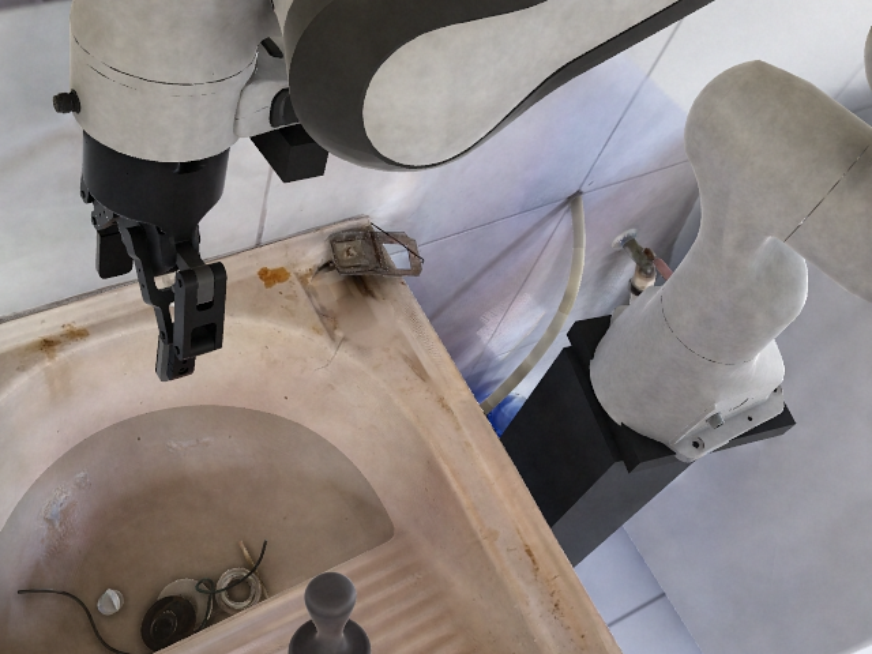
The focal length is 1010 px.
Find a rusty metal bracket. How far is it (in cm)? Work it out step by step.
Position in the image: (354, 258)
Edges: (331, 249), (418, 249)
Size in pixels = 418 - 331 = 87 px
True size: about 9.7 cm
Depth = focal length * true size / size in pixels = 1010 * 9.7 / 87 = 112.6 cm
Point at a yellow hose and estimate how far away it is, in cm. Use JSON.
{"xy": [487, 408], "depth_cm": 141.1}
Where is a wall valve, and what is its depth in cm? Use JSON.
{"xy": [636, 284], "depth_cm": 157.2}
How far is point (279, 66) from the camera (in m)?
0.520
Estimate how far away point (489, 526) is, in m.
0.974
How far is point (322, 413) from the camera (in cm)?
108.9
